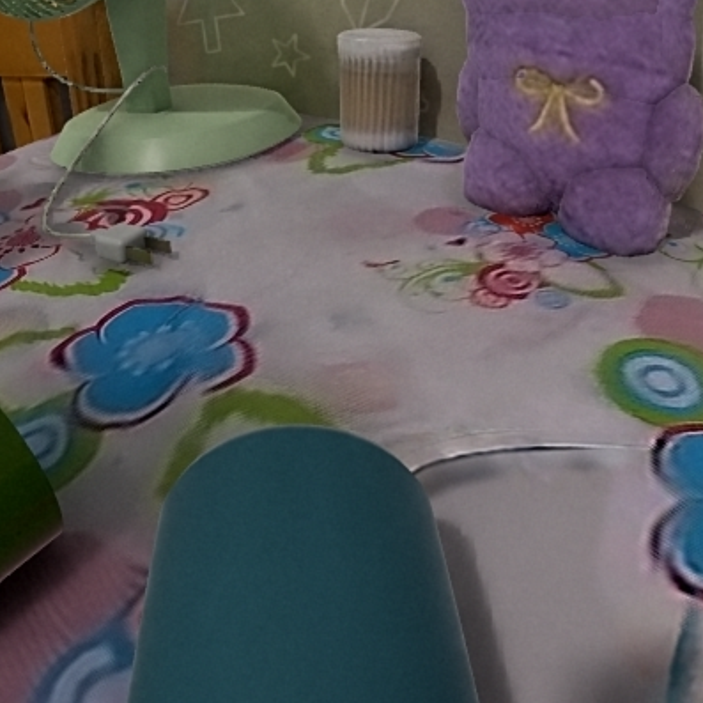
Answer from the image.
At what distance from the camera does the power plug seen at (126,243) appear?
About 0.308 meters

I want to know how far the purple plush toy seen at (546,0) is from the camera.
About 0.289 meters

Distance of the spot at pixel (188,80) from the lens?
About 0.590 meters

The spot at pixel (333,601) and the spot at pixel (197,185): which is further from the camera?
The spot at pixel (197,185)

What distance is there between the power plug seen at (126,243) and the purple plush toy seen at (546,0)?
About 0.229 meters

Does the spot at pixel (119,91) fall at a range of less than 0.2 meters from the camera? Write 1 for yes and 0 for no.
0

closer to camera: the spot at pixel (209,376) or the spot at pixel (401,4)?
The spot at pixel (209,376)

